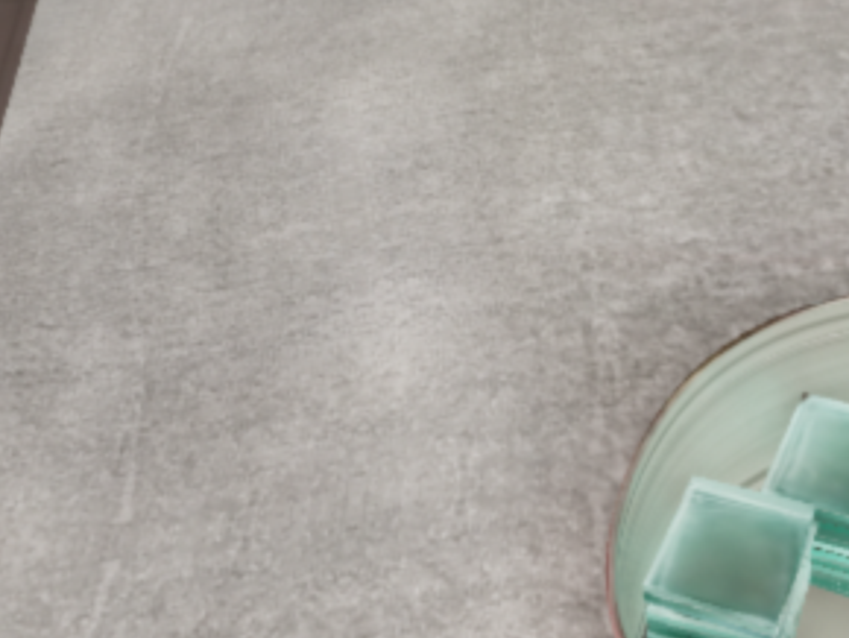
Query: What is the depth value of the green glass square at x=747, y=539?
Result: It's roughly 598 mm from the lens.
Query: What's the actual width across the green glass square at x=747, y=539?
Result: It's about 44 mm across.
